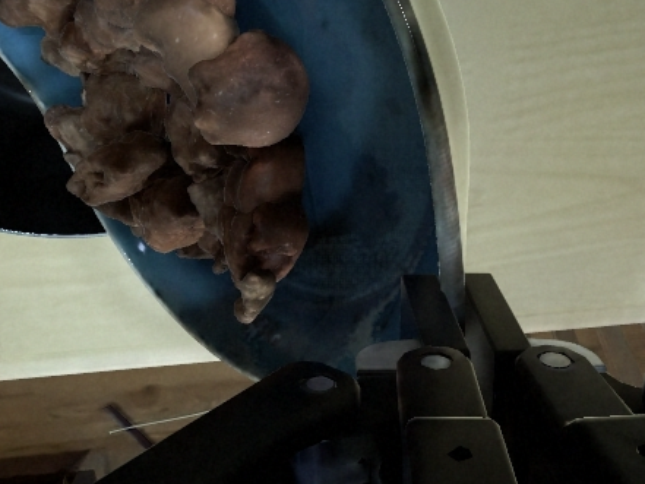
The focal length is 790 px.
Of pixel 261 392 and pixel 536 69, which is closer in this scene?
pixel 261 392

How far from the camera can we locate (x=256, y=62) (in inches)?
8.25

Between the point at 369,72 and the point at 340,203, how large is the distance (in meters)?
0.045

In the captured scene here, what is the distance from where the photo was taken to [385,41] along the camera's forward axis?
18.8cm

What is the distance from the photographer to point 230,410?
10.9 cm

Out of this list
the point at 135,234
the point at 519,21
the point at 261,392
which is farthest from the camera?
the point at 519,21

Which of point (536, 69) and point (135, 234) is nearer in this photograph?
point (135, 234)

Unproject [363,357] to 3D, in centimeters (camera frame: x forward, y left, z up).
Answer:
(13.5, -0.7, -1.9)

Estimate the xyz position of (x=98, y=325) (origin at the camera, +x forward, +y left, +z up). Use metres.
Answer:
(0.491, 0.137, -0.051)

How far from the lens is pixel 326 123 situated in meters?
0.218

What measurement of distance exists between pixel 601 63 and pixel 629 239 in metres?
0.130

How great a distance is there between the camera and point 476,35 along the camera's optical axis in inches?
15.27

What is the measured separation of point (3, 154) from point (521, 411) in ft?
0.981

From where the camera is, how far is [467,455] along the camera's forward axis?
93 mm

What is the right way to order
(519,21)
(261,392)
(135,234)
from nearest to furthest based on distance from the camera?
(261,392), (135,234), (519,21)

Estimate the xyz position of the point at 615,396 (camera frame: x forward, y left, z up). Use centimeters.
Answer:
(11.2, -4.1, -2.2)

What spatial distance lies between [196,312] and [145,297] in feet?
0.684

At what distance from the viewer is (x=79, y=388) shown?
167.2 cm

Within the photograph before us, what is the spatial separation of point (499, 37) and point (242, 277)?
22.6cm

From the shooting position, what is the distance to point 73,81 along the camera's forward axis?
282mm

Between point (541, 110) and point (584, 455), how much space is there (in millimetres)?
347

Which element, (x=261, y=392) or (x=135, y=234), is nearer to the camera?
(x=261, y=392)

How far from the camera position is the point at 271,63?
0.210m
